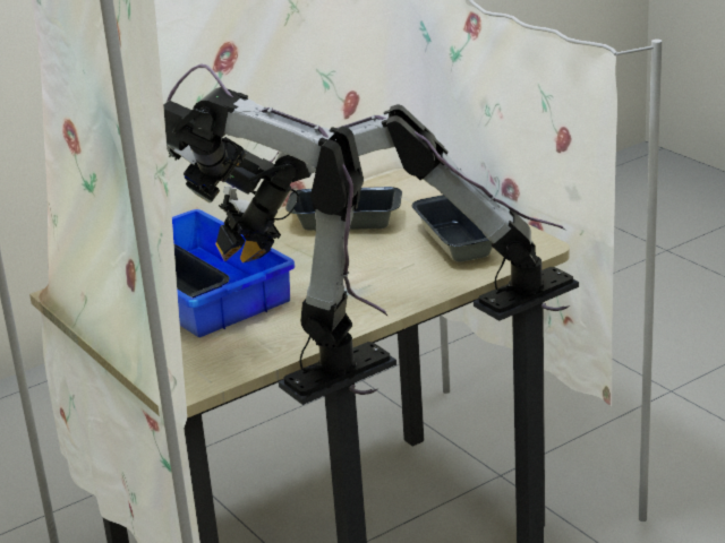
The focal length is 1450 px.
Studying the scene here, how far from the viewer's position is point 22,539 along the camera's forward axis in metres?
3.51

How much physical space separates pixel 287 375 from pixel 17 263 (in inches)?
66.25

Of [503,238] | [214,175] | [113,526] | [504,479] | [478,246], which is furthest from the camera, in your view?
[504,479]

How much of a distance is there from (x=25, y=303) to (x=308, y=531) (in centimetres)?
120.7

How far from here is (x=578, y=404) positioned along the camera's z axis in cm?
387.9

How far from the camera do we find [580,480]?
3.58 m

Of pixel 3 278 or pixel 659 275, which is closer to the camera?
pixel 3 278

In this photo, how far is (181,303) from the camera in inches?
111.34

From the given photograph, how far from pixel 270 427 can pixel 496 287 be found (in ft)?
3.96

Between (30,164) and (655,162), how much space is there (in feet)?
6.02

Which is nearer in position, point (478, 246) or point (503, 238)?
point (503, 238)

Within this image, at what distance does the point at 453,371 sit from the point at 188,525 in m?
1.59

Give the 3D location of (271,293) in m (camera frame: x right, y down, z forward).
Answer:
(-0.183, 0.044, 2.899)

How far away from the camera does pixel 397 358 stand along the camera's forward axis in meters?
4.16

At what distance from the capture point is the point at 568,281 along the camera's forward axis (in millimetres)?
2905

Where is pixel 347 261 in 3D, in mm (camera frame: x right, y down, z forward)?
(-27, -17, 2537)

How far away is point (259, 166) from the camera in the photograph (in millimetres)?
2804

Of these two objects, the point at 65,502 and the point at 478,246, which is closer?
the point at 478,246

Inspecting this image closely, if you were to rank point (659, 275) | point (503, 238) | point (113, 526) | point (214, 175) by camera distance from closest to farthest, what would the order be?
point (214, 175), point (503, 238), point (113, 526), point (659, 275)

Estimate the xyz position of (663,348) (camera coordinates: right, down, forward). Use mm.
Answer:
(853, 220, 4105)

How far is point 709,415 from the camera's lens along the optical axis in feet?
12.44

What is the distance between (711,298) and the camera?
4.35 metres

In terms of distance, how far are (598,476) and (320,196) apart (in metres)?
1.45
